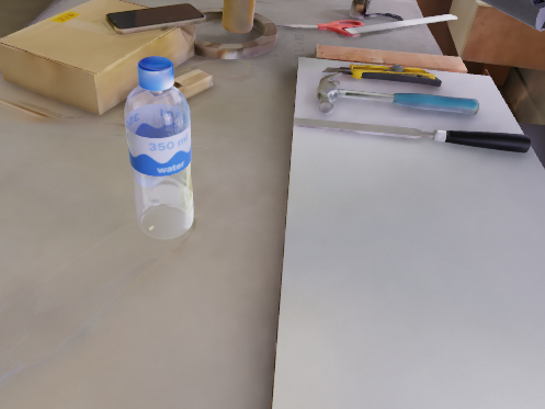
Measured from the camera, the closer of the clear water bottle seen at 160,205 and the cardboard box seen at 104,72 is the clear water bottle.
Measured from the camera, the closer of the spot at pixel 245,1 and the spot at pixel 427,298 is the spot at pixel 427,298.
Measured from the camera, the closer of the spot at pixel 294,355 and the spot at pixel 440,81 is the spot at pixel 294,355.
